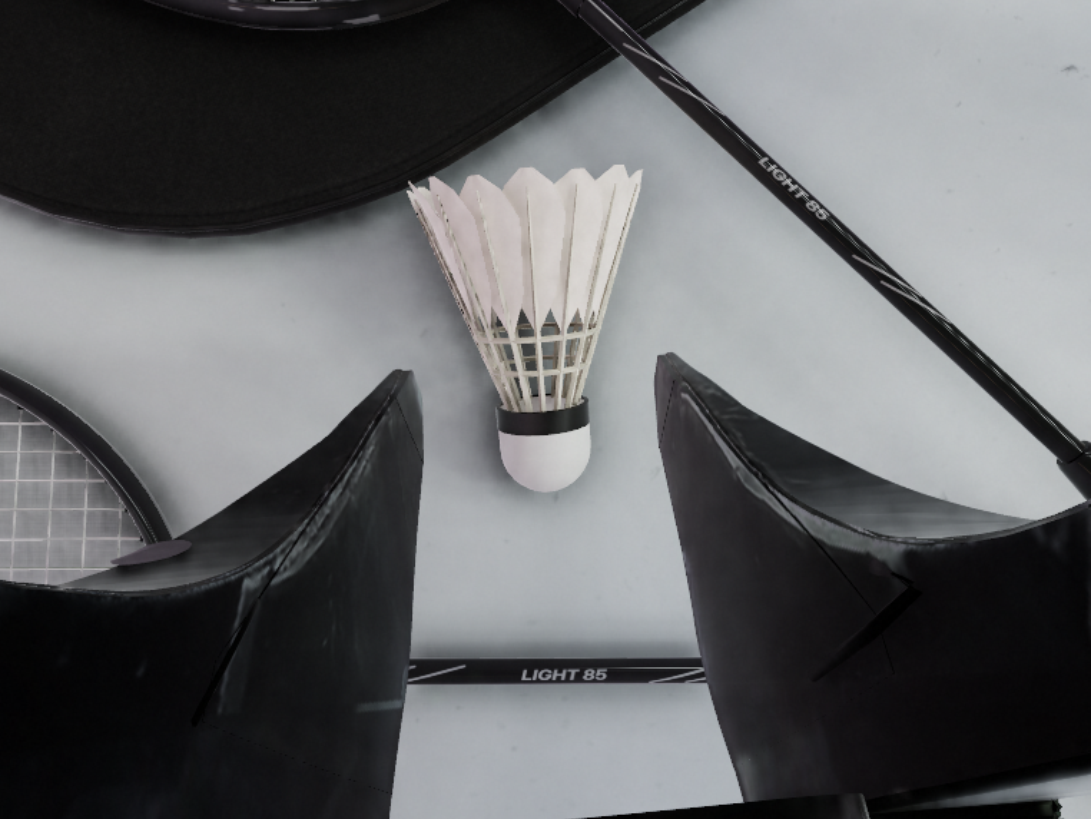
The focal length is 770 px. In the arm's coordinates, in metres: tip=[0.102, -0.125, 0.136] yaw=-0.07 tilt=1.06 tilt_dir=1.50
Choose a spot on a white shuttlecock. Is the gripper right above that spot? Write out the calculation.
White shuttlecock: pixel (550, 261)
Spot straight below the gripper: (537, 372)
Offset right in the image ≈ 0.005 m
Offset up in the image ≈ 0.025 m
Image right, in the arm's axes = (cos(yaw), sin(yaw)) = (cos(-0.07), sin(-0.07)) = (0.998, -0.070)
Image up, in the arm's axes = (-sin(yaw), cos(yaw)) = (0.070, 0.998)
Move = offset right × image right + offset up × image up = 0.005 × (0.998, -0.070) + 0.025 × (0.070, 0.998) = (0.007, 0.025) m
Goal = tip + move = (0.102, -0.125) + (0.007, 0.025) = (0.109, -0.100) m
Distance to move = √(0.007² + 0.025²) = 0.026 m
Lined up (within 0.02 m)? 0.026 ≥ 0.02, so no
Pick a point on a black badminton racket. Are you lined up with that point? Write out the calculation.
Black badminton racket: pixel (128, 484)
Spot straight below the gripper: (537, 372)
Offset right in the image ≈ -0.119 m
Offset up in the image ≈ -0.023 m
Image right, in the arm's axes = (cos(yaw), sin(yaw)) = (cos(-0.07), sin(-0.07)) = (0.998, -0.070)
Image up, in the arm's axes = (-sin(yaw), cos(yaw)) = (0.070, 0.998)
Move = offset right × image right + offset up × image up = -0.119 × (0.998, -0.070) + (-0.023) × (0.070, 0.998) = (-0.120, -0.015) m
Goal = tip + move = (0.102, -0.125) + (-0.120, -0.015) = (-0.018, -0.140) m
Distance to move = √((-0.120)² + (-0.015)²) = 0.121 m
Lined up (within 0.02 m)? 0.121 ≥ 0.02, so no
